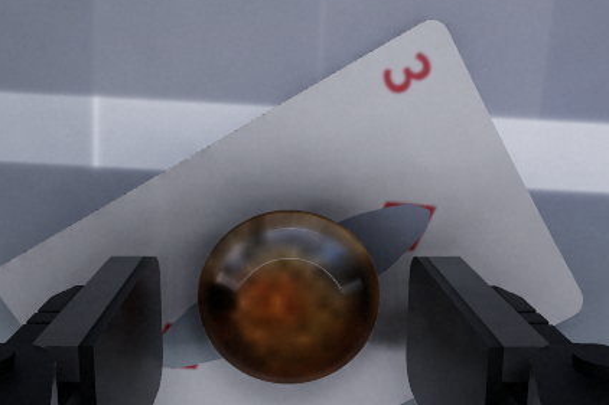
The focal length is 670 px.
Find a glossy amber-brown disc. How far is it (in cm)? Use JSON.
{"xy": [303, 299], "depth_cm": 10.6}
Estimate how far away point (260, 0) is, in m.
0.108
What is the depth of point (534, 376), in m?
0.061
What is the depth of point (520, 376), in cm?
7.1
